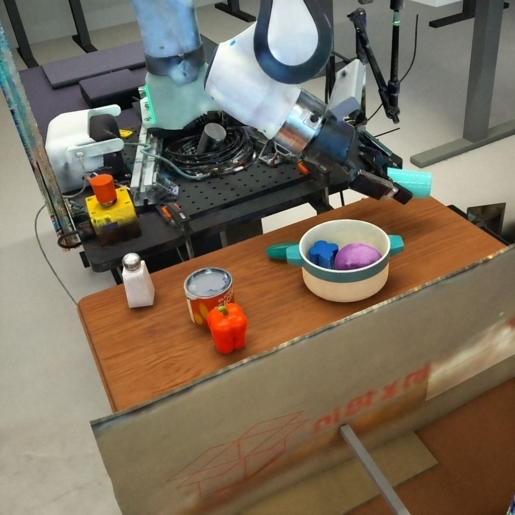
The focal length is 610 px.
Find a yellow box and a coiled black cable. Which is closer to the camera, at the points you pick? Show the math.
Yellow box: at (114, 217), depth ≈ 99.7 cm
Coiled black cable: at (191, 164), depth ≈ 113.4 cm
Comparison: 99.7 < 113.4
Closer: yellow box
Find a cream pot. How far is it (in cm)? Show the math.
Position in the image: (344, 230)
Edges: (300, 240), (387, 278)
Apparent size = √((387 - 300)² + (278 - 240)²) = 95 px
Actual size ≈ 13.0 cm
Distance = focal length × actual size / apparent size = 610 × 13.0 / 95 = 83.5 cm
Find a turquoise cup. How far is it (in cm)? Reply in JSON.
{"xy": [423, 183], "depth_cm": 91.2}
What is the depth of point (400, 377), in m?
0.70
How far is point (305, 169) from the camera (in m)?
1.10
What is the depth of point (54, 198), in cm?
105.6
